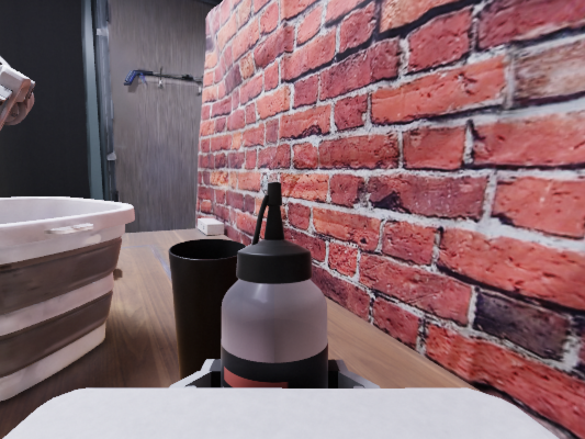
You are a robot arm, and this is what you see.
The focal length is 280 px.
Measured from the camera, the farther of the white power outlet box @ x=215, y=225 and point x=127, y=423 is the white power outlet box @ x=215, y=225.
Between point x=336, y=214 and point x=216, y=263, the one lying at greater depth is point x=336, y=214.
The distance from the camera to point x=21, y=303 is 274 millimeters.
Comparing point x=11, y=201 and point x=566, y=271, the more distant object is point x=11, y=201.
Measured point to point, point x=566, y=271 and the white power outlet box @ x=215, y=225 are 973 millimeters apart.
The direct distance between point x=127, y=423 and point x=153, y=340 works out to 361 millimeters.
